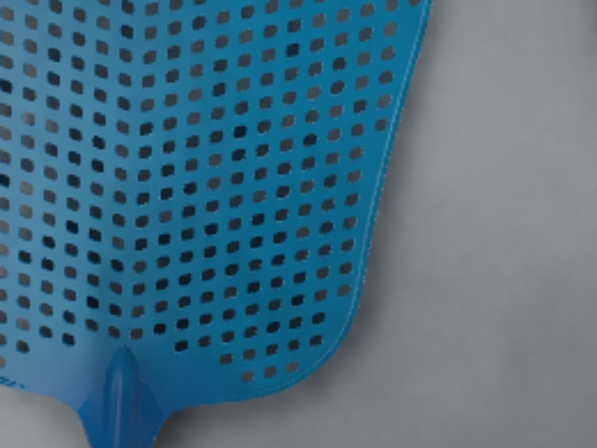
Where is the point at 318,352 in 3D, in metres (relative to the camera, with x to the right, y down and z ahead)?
(0.004, 0.025, 0.243)

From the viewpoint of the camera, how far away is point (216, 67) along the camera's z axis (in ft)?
0.782

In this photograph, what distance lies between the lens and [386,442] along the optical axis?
25.2cm

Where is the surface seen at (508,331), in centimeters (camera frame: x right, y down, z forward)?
(4.2, 2.1, 24.9)

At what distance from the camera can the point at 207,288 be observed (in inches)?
9.48

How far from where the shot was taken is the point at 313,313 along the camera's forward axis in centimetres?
24.2

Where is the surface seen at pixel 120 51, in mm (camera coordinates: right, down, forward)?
(-34, -32, 237)

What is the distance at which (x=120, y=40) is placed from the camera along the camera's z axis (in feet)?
0.767

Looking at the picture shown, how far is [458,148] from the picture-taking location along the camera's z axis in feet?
0.795

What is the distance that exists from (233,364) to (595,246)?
74 mm

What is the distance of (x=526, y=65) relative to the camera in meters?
0.240

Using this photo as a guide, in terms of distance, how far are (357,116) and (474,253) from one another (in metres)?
0.036

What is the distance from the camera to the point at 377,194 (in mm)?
239

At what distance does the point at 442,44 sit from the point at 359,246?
0.134ft

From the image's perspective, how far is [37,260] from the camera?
239mm

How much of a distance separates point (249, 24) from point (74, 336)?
0.224 feet
